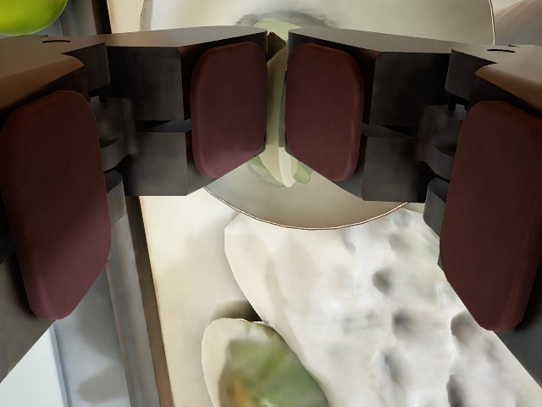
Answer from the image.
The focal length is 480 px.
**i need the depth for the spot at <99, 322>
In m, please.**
0.400 m

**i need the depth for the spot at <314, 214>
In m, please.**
0.201 m

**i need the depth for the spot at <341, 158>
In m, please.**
0.110 m

